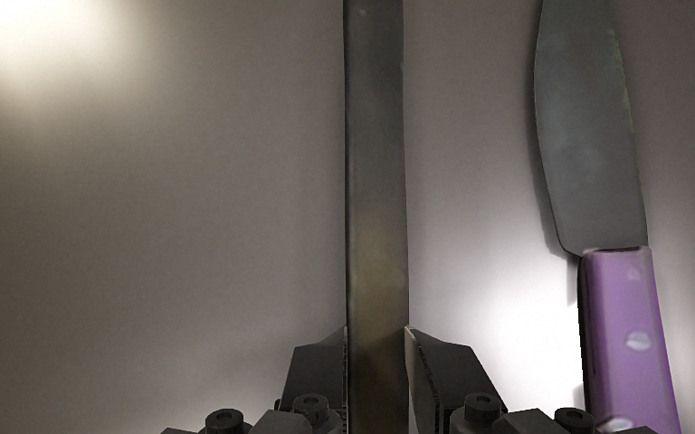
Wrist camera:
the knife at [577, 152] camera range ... 7.5 inches
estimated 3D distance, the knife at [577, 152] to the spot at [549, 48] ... 1.8 inches
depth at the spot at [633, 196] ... 7.3 inches
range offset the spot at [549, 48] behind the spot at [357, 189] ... 2.0 inches
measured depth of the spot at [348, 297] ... 5.6 inches
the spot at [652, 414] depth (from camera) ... 6.4 inches
